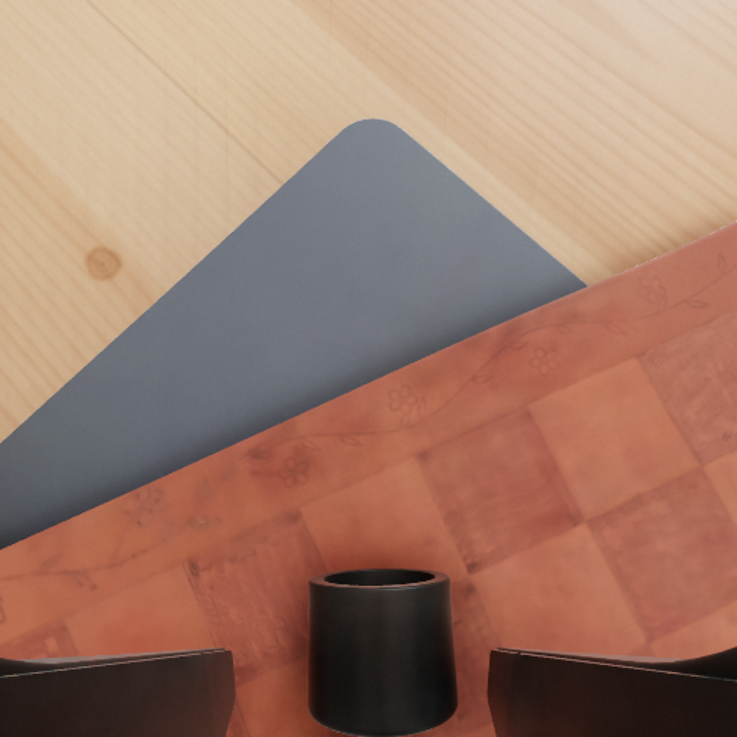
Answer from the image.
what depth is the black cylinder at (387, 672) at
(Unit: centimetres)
Looks like 9 centimetres.

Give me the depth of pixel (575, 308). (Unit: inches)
Pixel (575, 308) sits about 5 inches away.

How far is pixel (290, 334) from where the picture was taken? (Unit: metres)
I'd estimate 0.14 metres.

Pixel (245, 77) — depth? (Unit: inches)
Looks like 6 inches.

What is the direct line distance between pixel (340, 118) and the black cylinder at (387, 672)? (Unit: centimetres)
About 14 centimetres.

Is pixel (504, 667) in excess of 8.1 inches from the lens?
No.

